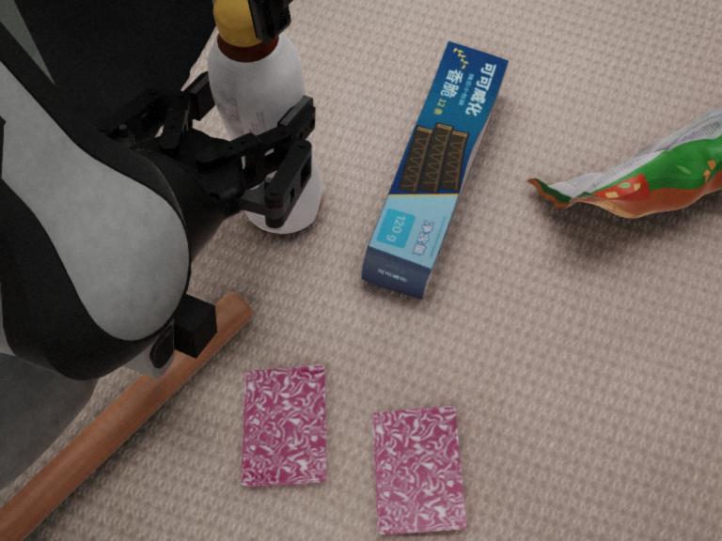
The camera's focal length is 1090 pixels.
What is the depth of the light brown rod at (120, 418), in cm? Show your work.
Real size ≈ 2.5 cm
Edges: (108, 405), (134, 432)
Apparent size = √((134 - 108)² + (432 - 405)²) = 37 px
Depth = focal length · real size / apparent size = 1090 · 2.5 / 37 = 73.6 cm
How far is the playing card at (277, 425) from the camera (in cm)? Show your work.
Real size ≈ 5.8 cm
Edges: (243, 425), (326, 425)
Apparent size = 326 - 243 = 83 px
Depth = focal length · real size / apparent size = 1090 · 5.8 / 83 = 76.2 cm
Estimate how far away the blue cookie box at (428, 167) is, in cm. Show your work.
Real size ≈ 5.0 cm
Edges: (402, 158), (465, 181)
Apparent size = √((465 - 402)² + (181 - 158)²) = 67 px
Depth = focal length · real size / apparent size = 1090 · 5.0 / 67 = 81.3 cm
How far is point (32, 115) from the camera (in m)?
0.41
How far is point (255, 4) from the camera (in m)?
0.62
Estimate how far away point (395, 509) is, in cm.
72.4
